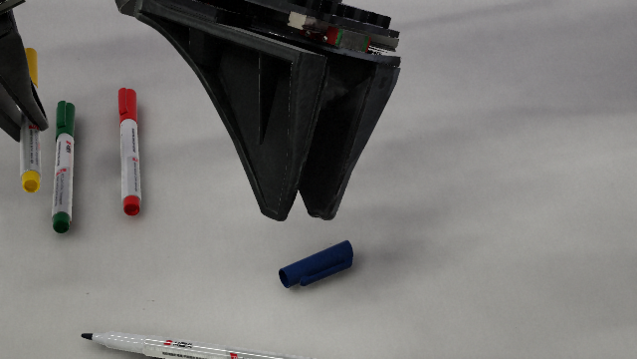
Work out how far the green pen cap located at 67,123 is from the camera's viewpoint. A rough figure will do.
Depth: 0.95 meters.
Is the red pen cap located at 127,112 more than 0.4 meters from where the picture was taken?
Yes.
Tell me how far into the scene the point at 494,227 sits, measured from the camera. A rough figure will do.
0.83 meters, roughly.
